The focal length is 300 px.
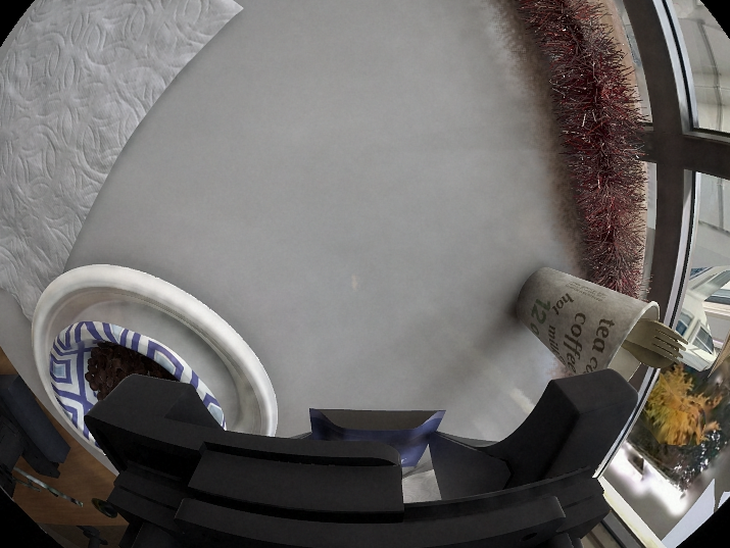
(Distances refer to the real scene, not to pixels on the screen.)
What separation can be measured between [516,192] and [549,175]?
44 mm

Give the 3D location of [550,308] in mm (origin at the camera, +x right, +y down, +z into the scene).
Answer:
(148, 27, 206)

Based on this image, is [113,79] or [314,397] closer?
[113,79]

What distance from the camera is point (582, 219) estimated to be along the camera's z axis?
0.242m

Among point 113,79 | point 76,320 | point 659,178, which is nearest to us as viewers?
point 113,79

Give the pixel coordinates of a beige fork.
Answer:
(648, 327)

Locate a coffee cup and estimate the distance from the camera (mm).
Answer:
(546, 305), 211 mm

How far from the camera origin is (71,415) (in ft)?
0.442

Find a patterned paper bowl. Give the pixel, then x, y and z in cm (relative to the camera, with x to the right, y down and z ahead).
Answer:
(69, 361), at (-21.3, 6.2, 13.3)

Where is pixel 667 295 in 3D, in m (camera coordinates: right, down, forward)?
(0.451, 0.030, 0.283)

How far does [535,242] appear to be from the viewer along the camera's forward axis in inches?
9.17

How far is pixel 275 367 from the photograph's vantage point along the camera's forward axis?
20.8cm

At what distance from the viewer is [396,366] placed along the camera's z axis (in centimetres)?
23.7

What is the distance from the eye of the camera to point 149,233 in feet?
0.500

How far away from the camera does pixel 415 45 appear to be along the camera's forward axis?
6.04 inches

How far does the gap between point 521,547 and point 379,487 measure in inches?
0.90

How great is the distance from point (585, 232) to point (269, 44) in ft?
1.051

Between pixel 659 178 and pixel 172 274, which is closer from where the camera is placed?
pixel 172 274

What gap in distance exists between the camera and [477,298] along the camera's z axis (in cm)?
23.5

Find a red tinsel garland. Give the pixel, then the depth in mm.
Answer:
(598, 166), 192 mm

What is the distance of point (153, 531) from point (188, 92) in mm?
193
